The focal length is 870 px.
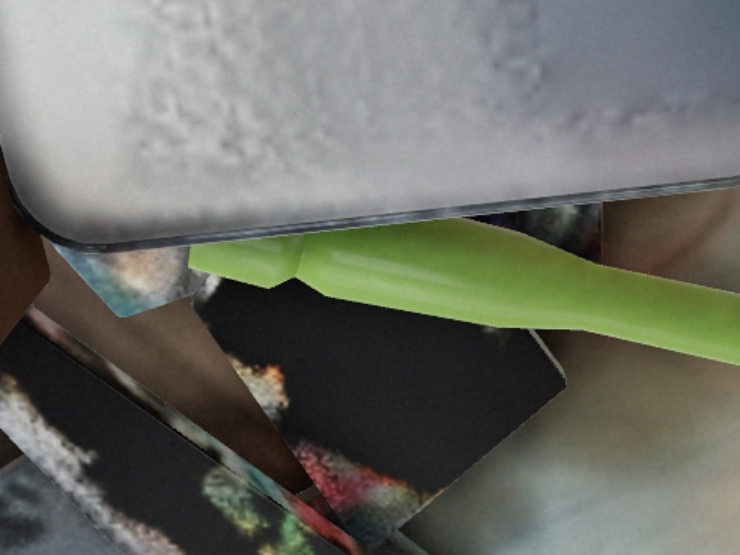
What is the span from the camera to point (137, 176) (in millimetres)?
80

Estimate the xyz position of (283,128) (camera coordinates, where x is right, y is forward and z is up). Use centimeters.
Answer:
(-0.8, 7.8, 1.3)

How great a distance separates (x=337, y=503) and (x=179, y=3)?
0.261 feet

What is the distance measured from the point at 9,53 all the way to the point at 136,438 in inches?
2.21

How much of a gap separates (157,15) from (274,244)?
29 mm

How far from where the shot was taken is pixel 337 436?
12.4 centimetres

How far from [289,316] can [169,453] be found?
0.078 feet

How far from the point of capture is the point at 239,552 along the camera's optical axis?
12.2 centimetres

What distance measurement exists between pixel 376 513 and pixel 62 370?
49 millimetres

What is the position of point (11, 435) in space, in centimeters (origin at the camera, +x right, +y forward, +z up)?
(-4.7, 11.6, -2.1)

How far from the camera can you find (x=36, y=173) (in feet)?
0.265

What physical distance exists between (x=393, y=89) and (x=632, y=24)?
21 millimetres

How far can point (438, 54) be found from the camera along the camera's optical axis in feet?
0.244

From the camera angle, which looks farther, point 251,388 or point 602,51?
point 251,388

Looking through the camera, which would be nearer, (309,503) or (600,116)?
(600,116)

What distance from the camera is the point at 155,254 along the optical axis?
11.6cm

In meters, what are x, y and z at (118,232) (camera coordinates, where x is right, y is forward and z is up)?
(-0.024, 0.083, 0.004)

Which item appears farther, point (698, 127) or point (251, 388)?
point (251, 388)

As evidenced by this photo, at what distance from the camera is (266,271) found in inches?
3.82

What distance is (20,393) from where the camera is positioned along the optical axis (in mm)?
113

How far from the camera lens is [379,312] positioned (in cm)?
11.5
